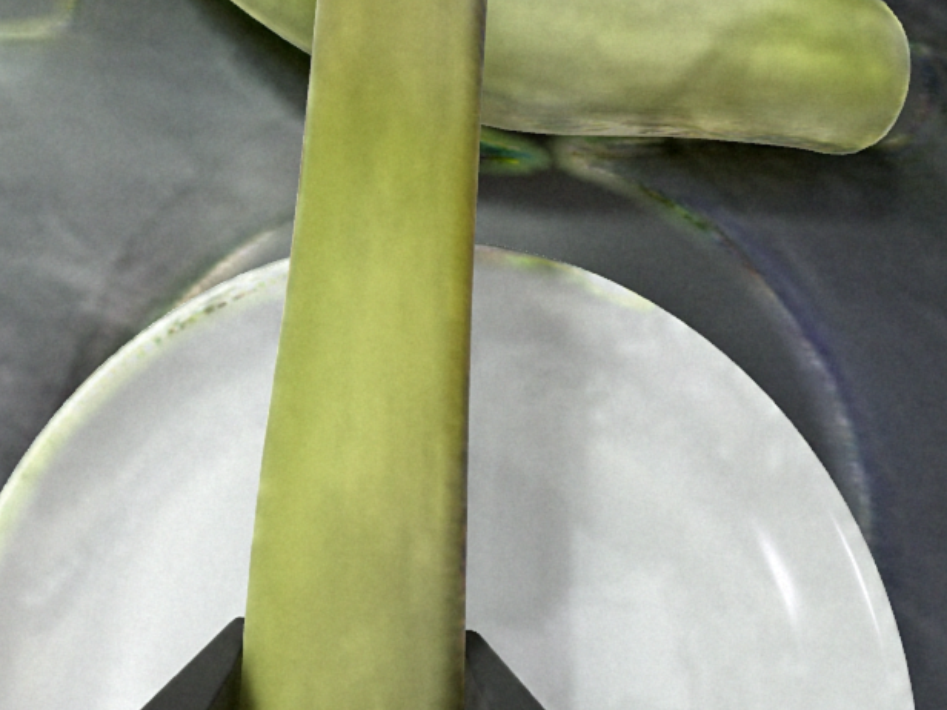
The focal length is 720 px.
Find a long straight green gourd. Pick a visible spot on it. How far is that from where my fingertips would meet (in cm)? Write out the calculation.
Where the fingertips would meet: at (354, 657), depth ≈ 10.6 cm
Long straight green gourd: at (323, 566), depth ≈ 8.6 cm
Ahead = object depth - fingertip depth = 8.6 - 10.6 = -2.0 cm
Right of the fingertips ≈ -0.3 cm
Down from the fingertips ≈ -2.0 cm
Total distance = √(ahead² + right² + down²) = √((-2.0)² + (-0.3)² + (-2.0)²) = 2.8 cm
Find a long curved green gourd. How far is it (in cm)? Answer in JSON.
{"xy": [569, 37], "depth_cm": 16.5}
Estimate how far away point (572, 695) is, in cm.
16.7
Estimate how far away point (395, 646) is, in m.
0.08
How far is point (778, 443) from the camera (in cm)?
16.4
